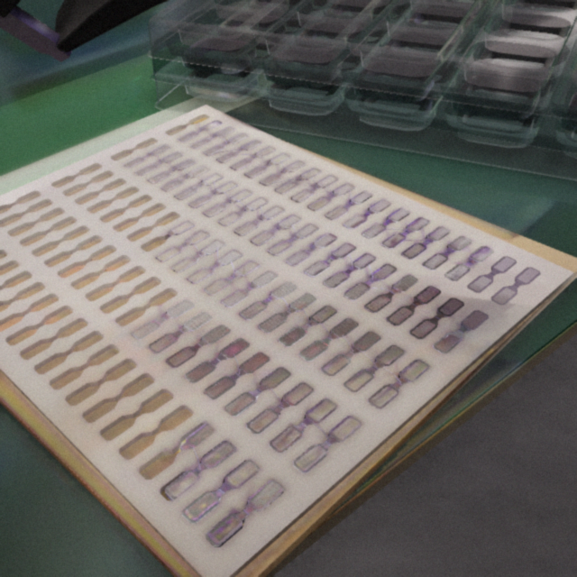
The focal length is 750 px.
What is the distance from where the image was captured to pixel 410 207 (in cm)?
45.5

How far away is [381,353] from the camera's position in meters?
0.363

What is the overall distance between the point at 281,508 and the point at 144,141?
32.1 centimetres

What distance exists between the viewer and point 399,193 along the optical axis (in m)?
0.473

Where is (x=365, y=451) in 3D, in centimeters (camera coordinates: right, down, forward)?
(3.3, 6.9, 32.0)

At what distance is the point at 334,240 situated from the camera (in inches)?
17.12

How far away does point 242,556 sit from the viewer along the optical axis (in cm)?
28.6

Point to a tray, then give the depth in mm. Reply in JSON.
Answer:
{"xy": [458, 148], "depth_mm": 506}

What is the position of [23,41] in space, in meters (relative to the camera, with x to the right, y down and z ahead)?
(-0.064, -0.060, 0.183)

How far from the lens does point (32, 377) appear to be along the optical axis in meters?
0.365

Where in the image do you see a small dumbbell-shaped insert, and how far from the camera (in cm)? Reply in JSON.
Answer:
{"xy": [189, 514], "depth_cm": 30.2}

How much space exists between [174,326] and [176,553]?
12.6cm

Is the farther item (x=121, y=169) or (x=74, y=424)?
(x=121, y=169)

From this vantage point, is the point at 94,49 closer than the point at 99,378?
No

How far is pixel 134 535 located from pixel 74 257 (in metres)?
0.189

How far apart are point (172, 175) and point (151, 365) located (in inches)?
6.87

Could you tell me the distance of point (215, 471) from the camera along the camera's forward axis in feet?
1.039

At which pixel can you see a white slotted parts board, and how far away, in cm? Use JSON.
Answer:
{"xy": [115, 389], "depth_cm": 35.5}

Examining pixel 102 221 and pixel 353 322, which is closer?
pixel 353 322

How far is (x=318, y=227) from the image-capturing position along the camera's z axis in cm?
44.5
